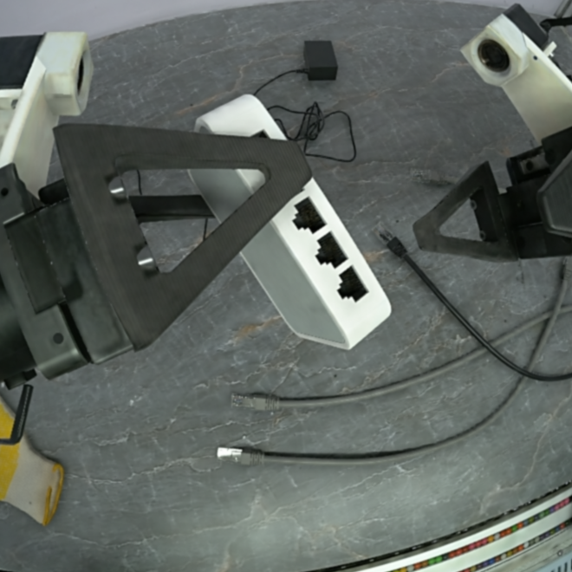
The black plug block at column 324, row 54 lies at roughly 16.5 inches from the camera.
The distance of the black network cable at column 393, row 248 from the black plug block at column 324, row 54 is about 9.9 inches.
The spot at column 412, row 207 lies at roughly 15.8 inches from the camera.
